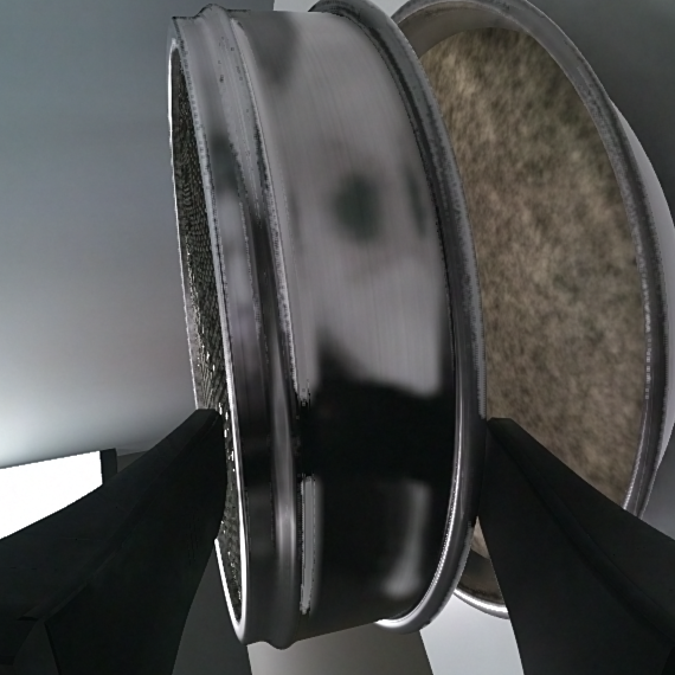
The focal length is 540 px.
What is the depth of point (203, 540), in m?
0.107
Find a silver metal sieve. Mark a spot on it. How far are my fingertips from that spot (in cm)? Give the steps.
Where the fingertips would meet: pixel (351, 450), depth: about 12.3 cm
Silver metal sieve: pixel (261, 156), depth: about 10.1 cm
Forward = object depth - fingertip depth = 10.1 - 12.3 = -2.2 cm
Right of the fingertips: about -1.8 cm
Down from the fingertips: about -5.9 cm
Distance = sqrt(forward^2 + right^2 + down^2) = sqrt((-2.2)^2 + (-1.8)^2 + (-5.9)^2) = 6.5 cm
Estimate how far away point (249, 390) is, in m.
0.099
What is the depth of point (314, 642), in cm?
65.6
